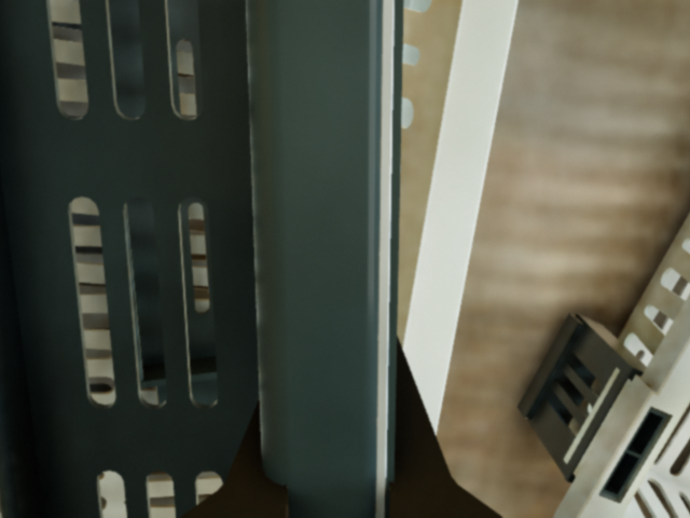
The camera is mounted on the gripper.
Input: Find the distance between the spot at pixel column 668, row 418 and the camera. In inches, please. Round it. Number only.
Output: 14
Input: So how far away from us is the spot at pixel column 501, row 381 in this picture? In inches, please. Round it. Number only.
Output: 17
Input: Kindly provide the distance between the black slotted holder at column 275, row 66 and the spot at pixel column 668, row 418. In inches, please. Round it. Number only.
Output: 12
